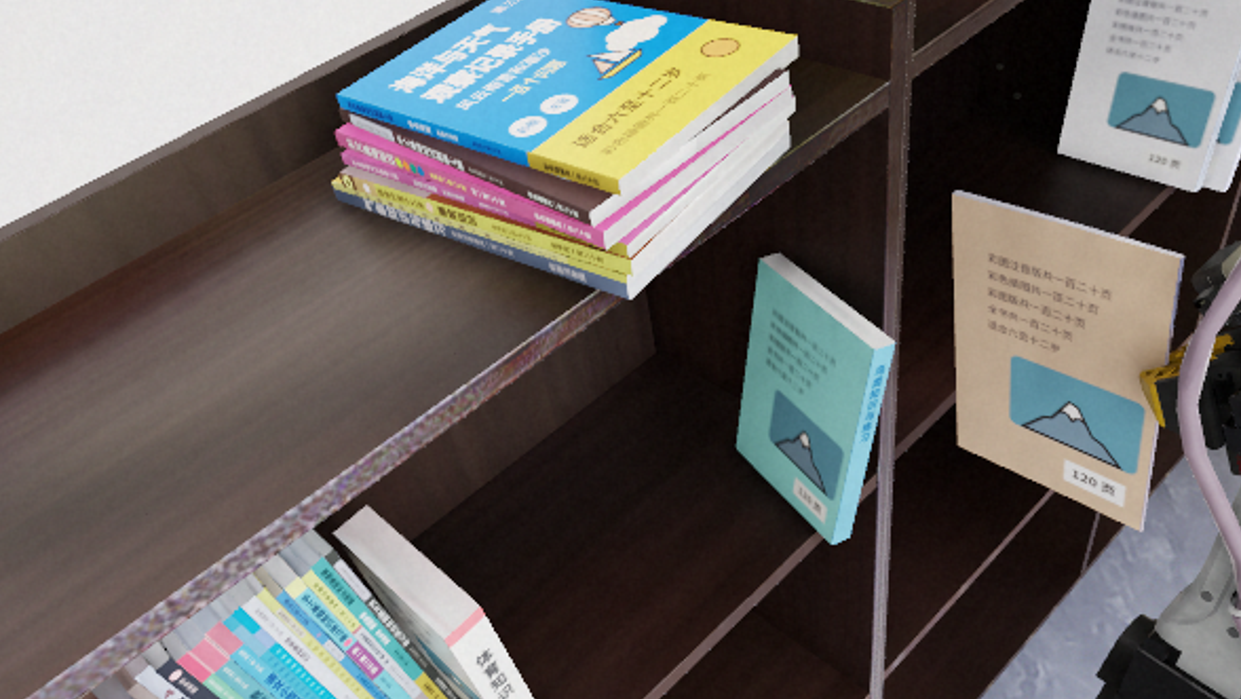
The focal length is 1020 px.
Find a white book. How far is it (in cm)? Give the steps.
Location: (1182, 47)
Opposite edges: (1083, 40), (1234, 83)
Apparent size = sqrt((1234 - 1083)^2 + (83 - 40)^2) = 157 px
Physical size: about 16.3 cm
Distance = focal length * physical size / apparent size = 1020 * 16.3 / 157 = 105.9 cm
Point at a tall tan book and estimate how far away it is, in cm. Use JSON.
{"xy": [1077, 395], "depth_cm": 77.8}
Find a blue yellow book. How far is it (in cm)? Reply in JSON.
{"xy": [507, 58], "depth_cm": 63.7}
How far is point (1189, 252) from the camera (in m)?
1.460
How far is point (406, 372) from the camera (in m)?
0.537
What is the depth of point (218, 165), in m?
0.679
